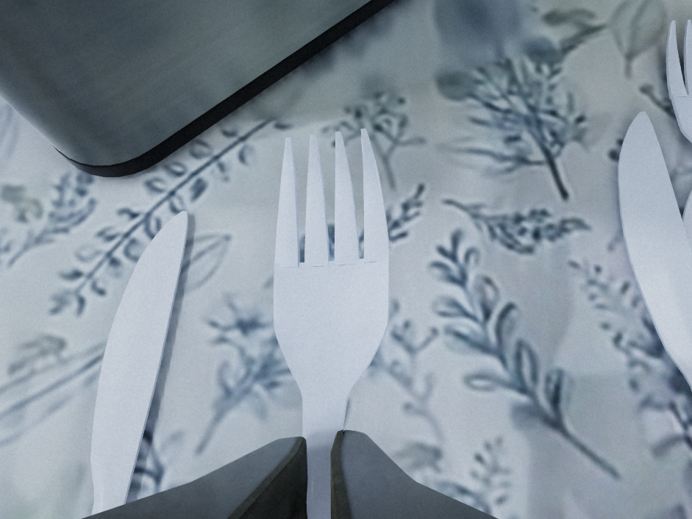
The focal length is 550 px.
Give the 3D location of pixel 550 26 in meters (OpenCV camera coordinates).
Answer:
(0.072, -0.082, 0.193)

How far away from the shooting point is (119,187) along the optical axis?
0.181 m

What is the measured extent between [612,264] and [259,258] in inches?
4.23

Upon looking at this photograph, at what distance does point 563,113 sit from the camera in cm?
18.2

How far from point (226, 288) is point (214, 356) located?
21mm

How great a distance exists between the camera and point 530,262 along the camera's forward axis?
0.545 feet

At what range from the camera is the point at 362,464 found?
0.215 ft

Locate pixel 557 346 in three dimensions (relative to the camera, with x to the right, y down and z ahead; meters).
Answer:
(0.061, 0.025, 0.158)

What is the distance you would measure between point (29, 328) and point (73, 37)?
0.089 meters

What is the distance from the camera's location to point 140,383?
6.19 inches

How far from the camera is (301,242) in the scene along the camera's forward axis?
0.172 meters

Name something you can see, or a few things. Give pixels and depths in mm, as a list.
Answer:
- white knife [657,259]: 161 mm

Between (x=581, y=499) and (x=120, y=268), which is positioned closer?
(x=581, y=499)

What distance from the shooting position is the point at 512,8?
0.644 feet

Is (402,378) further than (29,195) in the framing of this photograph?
No

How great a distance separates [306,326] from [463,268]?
75 mm

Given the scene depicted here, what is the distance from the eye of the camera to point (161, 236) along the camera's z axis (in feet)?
0.564

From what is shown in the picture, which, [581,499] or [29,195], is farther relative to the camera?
[29,195]
